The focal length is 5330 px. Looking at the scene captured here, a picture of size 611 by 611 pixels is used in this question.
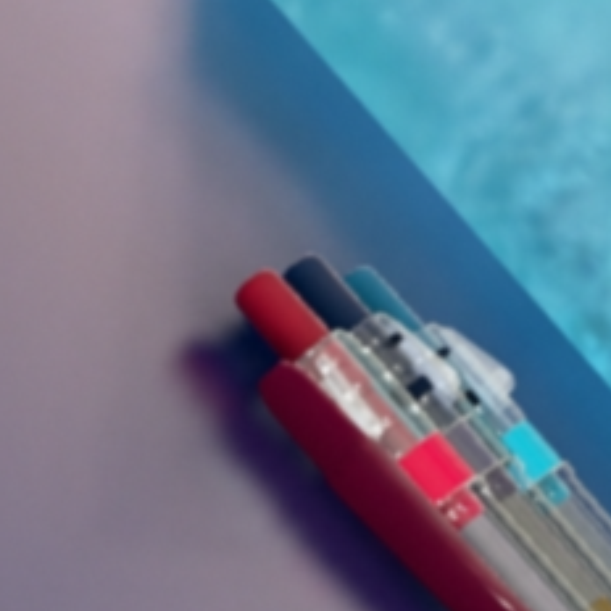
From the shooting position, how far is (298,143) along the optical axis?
0.668m

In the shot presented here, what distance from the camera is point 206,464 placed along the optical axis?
0.552 metres

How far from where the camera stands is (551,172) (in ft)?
2.493

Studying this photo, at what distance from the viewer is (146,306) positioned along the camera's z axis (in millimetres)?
574

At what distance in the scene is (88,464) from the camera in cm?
52.4

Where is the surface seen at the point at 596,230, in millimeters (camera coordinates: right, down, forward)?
(41, -11, 758)

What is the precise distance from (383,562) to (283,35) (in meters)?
0.141

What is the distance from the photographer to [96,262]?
1.875ft

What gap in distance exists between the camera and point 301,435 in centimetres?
57.8

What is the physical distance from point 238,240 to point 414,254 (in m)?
0.060

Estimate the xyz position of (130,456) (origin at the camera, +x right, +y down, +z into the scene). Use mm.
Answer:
(-18, 15, 535)

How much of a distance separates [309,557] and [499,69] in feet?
0.707

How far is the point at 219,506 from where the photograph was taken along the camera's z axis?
54.6 cm

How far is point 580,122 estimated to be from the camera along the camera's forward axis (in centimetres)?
75.9

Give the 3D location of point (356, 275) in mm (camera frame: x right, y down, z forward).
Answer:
(6, -4, 618)
